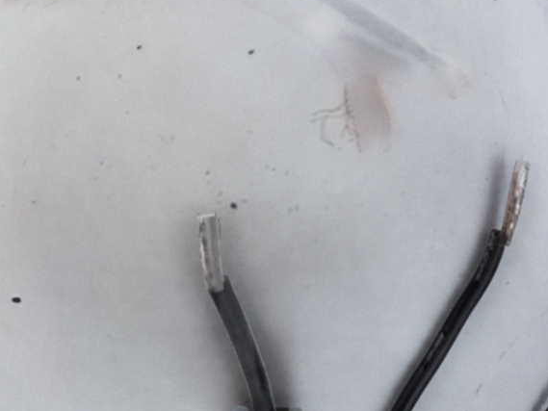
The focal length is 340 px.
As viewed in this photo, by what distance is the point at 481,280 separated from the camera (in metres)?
0.076

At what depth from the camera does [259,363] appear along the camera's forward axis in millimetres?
69

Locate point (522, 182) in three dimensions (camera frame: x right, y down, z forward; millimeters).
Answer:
(63, -9, 72)

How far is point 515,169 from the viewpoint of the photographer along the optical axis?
0.240 feet

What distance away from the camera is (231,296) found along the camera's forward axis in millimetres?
68

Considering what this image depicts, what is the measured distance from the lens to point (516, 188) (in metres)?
0.072

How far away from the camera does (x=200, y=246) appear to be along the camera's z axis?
0.065 metres

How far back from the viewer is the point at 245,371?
6.9cm

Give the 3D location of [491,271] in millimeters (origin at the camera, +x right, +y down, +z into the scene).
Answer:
(57, 16, 76)

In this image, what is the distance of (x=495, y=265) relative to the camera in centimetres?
7.6

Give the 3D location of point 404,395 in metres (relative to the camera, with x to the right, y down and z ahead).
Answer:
(0.036, 0.051, 0.079)

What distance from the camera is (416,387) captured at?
0.077 metres
